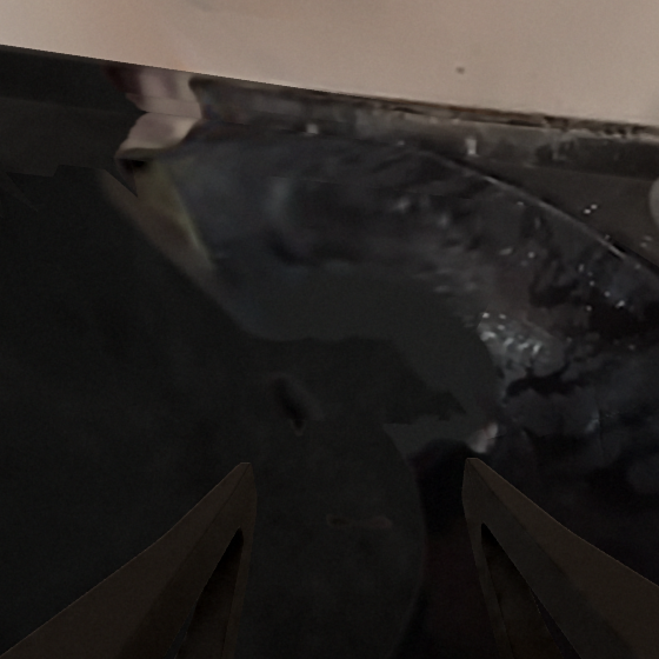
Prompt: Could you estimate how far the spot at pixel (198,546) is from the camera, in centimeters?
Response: Its depth is about 7cm.

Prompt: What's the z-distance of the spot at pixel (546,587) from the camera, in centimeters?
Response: Roughly 6cm from the viewpoint.

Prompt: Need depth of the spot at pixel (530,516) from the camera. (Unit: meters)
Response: I'd estimate 0.07m.

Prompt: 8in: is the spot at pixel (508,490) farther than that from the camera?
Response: no

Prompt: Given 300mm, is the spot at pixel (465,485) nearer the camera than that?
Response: yes

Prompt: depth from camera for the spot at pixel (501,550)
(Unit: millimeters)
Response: 90mm.

